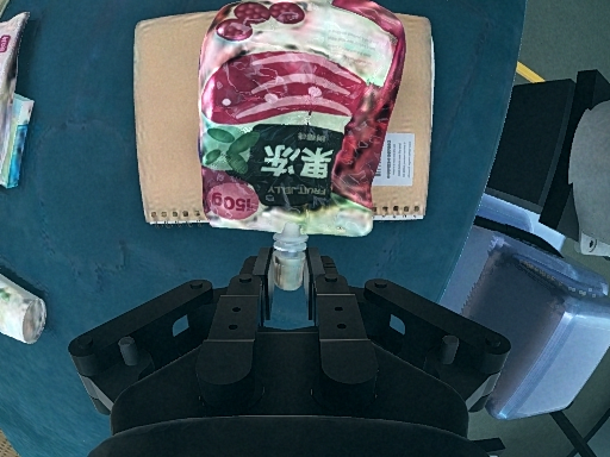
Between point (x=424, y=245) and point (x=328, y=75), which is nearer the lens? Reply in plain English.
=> Point (x=328, y=75) is nearer.
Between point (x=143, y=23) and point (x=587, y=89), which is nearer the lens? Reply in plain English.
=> Point (x=143, y=23) is nearer.
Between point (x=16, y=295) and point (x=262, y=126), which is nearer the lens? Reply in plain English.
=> Point (x=262, y=126) is nearer.
